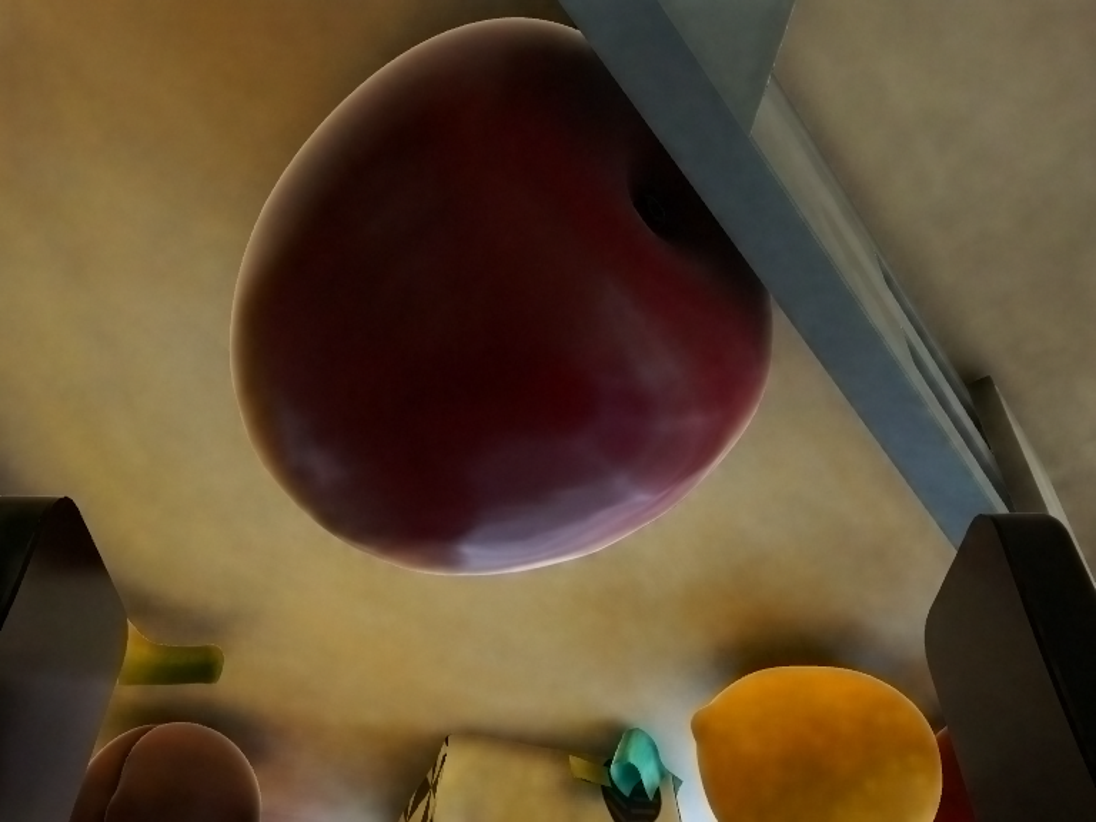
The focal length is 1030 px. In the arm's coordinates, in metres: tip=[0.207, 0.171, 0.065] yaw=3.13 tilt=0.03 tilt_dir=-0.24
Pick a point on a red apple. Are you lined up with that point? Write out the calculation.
Red apple: pixel (403, 347)
Going straight down, the gripper lands at: (544, 388)
Gap right in the image ≈ -0.017 m
Gap up in the image ≈ 0.002 m
Image right, in the arm's axes = (cos(yaw), sin(yaw)) = (cos(3.13), sin(3.13)) = (-1.000, 0.012)
Image up, in the arm's axes = (-sin(yaw), cos(yaw)) = (-0.012, -1.000)
Move = gap right · image right + gap up · image up = -0.017 · (-1.000, 0.012) + 0.002 · (-0.012, -1.000) = (0.017, -0.002) m
Target = tip + move = (0.207, 0.171) + (0.017, -0.002) = (0.224, 0.169) m
Distance to move = √(0.017² + (-0.002)²) = 0.017 m
Lined up (within 0.02 m)? 0.017 < 0.02, so yes
